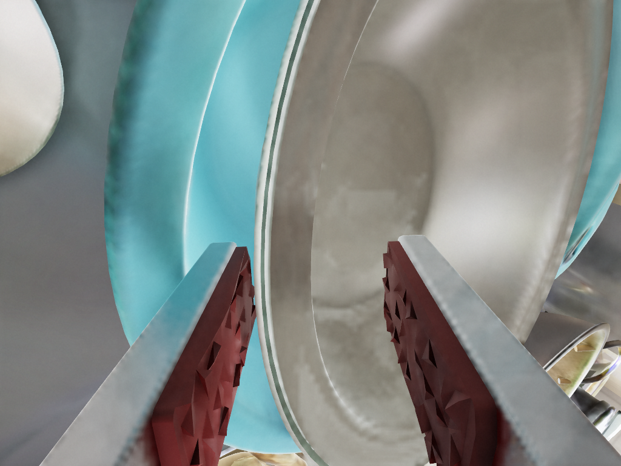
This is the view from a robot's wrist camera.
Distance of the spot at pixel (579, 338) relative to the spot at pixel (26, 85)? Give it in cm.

40.2 cm

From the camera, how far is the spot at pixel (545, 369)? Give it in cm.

28.9 cm

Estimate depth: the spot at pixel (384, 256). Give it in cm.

6.8 cm

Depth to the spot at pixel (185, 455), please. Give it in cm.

3.5 cm

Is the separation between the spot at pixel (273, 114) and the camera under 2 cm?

No

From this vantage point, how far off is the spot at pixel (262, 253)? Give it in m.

0.058 m

